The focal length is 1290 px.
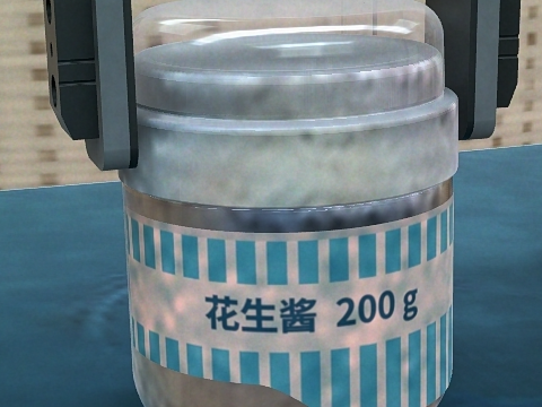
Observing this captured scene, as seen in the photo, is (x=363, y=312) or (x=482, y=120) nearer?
(x=363, y=312)

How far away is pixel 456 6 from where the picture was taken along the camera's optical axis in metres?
0.27

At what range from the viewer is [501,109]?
3.416 ft

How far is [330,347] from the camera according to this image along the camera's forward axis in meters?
0.24

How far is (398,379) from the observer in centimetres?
25.3

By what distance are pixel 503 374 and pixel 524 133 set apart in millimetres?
764

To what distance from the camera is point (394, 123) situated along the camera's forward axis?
23.9cm

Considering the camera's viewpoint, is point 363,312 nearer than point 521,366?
Yes

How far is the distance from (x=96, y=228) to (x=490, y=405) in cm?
18.9

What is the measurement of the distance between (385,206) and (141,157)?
4.8cm

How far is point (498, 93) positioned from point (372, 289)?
0.06 meters

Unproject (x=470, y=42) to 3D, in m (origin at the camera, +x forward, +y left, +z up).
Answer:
(0.262, -0.041, 0.033)

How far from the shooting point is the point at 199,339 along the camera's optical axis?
24.9cm

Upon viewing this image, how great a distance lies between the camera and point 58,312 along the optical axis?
36.4cm

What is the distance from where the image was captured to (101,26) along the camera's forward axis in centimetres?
23.8

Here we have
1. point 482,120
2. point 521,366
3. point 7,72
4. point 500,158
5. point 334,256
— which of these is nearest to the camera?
point 334,256

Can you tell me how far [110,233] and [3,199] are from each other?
6.6cm

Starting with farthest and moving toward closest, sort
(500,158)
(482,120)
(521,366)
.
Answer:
1. (500,158)
2. (521,366)
3. (482,120)

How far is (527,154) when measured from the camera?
54.8cm

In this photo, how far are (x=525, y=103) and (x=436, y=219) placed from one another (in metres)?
0.82

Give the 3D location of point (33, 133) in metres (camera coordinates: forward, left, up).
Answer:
(0.938, 0.172, 0.050)

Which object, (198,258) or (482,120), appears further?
(482,120)

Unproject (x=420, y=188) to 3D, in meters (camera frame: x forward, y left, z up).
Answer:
(0.247, -0.029, 0.003)
